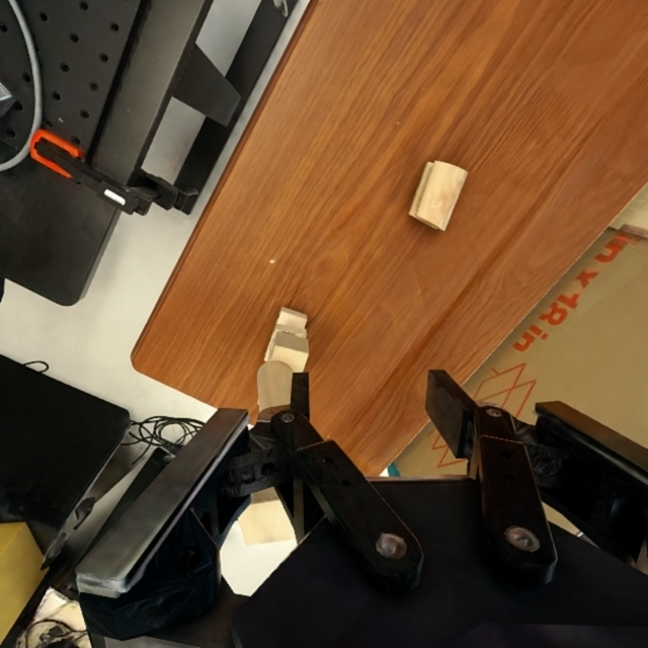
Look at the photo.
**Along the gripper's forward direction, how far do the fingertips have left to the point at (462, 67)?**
185 mm

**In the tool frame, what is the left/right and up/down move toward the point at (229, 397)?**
119 mm to the left, then 122 mm down

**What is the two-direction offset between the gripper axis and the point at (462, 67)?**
105 mm to the right, then 198 mm up

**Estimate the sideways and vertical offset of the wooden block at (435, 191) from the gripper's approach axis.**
84 mm to the right, then 99 mm up

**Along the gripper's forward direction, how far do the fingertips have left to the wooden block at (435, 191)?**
166 mm

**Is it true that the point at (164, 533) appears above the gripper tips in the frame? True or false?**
false

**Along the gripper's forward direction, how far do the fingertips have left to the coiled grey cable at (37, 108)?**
216 mm

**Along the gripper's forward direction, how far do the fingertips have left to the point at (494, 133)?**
191 mm

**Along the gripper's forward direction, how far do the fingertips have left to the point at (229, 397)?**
222 mm

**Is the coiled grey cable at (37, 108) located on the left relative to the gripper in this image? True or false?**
true

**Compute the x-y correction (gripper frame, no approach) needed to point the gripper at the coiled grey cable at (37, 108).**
264 mm to the left, then 171 mm up

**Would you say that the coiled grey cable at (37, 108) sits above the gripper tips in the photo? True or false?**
true

